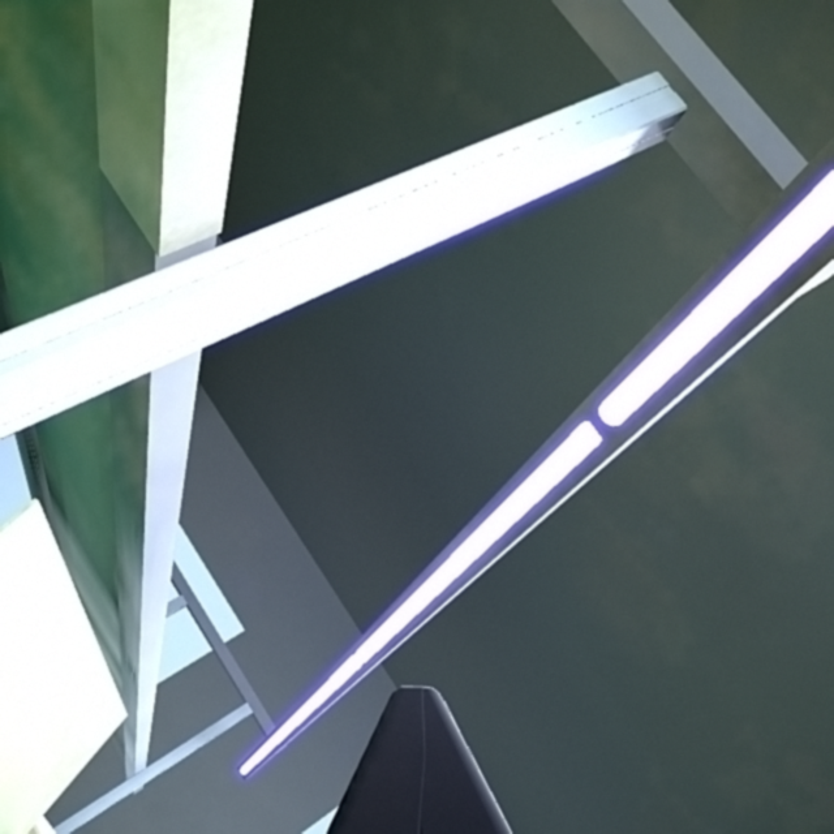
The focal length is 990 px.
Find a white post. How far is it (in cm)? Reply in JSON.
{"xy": [395, 227], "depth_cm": 64.5}
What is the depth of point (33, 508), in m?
0.761
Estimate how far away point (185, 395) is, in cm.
78.1
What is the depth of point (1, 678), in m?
0.808
